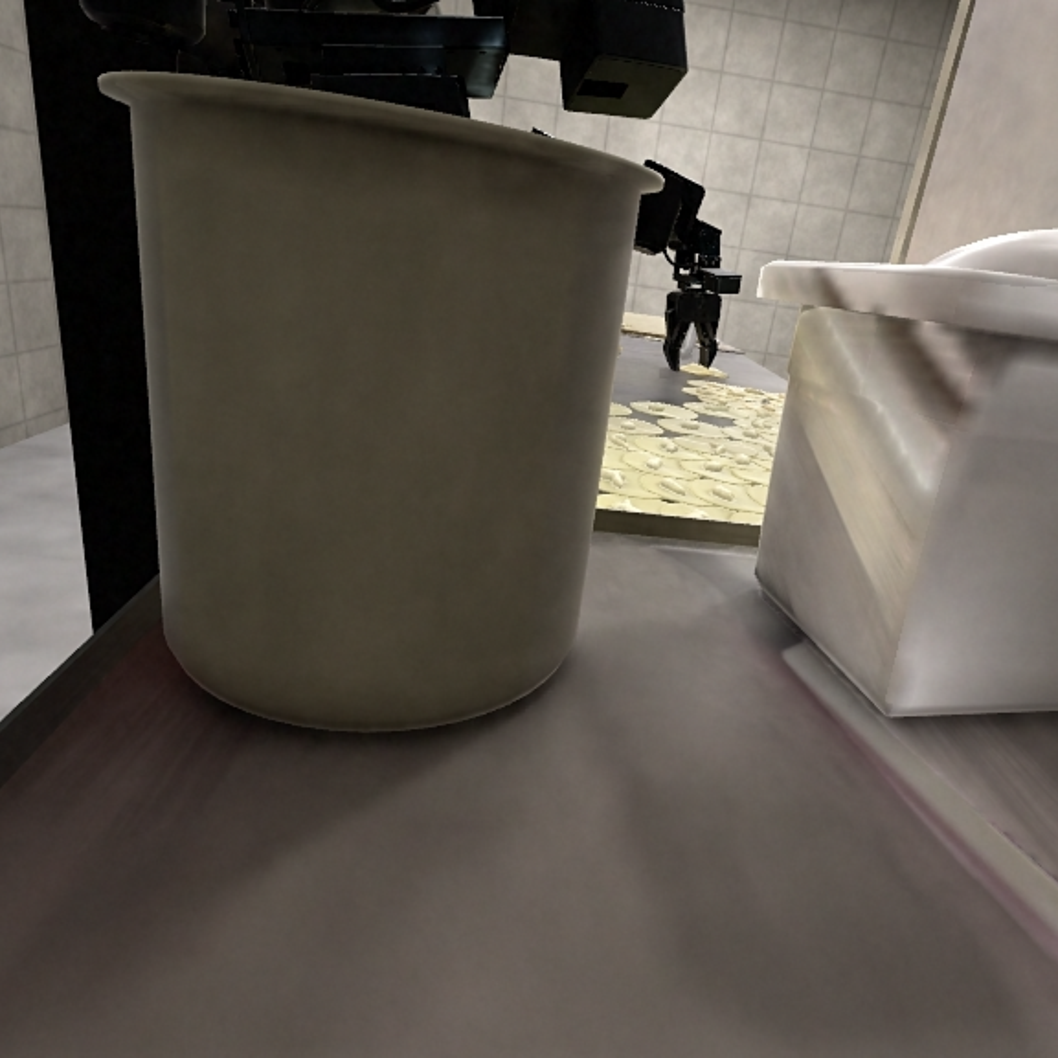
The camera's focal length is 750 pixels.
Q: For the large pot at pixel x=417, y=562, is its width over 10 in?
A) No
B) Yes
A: A
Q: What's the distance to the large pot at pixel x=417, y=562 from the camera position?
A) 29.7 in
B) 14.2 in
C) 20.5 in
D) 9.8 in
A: D
